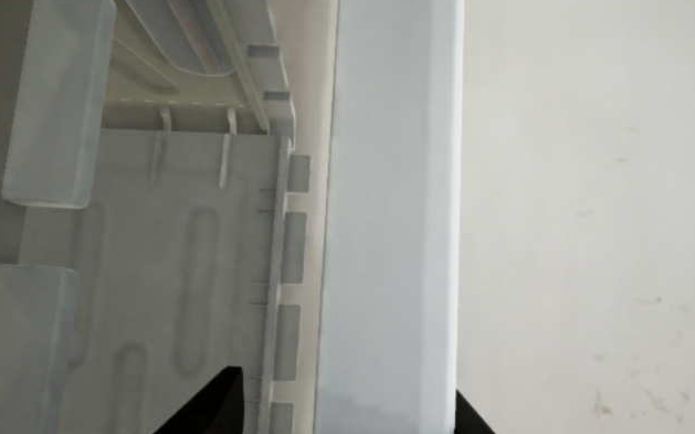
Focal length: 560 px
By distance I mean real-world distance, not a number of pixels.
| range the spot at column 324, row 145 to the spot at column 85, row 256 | 22.1 cm. |
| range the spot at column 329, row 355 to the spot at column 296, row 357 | 34.8 cm. |
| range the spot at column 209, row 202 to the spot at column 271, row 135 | 7.9 cm. |
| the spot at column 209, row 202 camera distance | 44.2 cm. |
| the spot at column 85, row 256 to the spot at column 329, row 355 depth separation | 36.1 cm. |
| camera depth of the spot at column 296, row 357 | 41.7 cm. |
